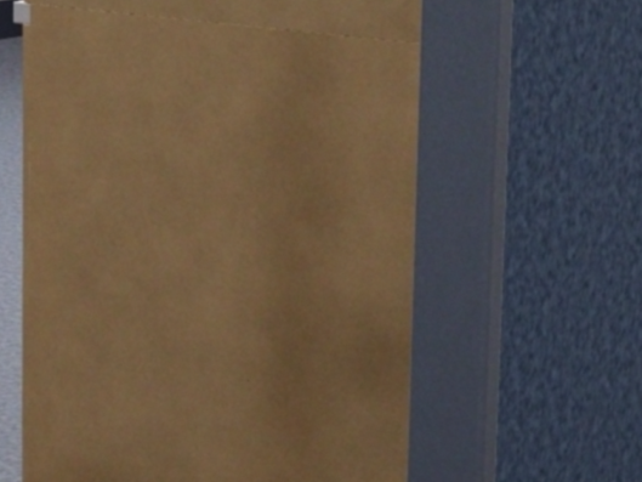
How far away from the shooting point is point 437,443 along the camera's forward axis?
1.335m

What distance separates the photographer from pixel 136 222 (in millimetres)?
2173

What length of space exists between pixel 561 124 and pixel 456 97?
0.083 metres

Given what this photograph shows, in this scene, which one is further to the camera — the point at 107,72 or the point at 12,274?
the point at 12,274

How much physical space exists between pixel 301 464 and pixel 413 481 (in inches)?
30.82

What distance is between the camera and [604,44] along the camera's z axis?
138.8cm

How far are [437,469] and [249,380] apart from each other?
0.810 meters

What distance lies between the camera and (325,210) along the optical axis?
6.800ft

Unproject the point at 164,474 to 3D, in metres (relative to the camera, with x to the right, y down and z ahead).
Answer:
(-0.131, 0.195, 2.201)

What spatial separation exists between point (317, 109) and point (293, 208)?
84mm

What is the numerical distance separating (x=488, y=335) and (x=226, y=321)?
2.771 feet

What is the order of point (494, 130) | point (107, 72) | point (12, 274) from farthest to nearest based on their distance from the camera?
point (12, 274) → point (107, 72) → point (494, 130)

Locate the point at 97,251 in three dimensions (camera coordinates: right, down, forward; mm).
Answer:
(-187, 9, 2200)

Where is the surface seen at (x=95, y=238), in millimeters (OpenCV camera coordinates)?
(-189, -2, 2199)

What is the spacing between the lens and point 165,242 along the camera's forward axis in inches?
85.07

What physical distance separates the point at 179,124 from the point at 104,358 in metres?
0.220

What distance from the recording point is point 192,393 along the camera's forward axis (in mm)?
2172

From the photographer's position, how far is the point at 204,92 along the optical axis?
2.116 m

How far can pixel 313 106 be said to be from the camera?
6.767ft

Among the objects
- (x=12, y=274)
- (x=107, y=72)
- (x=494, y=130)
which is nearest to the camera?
(x=494, y=130)

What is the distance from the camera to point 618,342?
57.12 inches

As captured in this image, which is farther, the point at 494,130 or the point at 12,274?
the point at 12,274
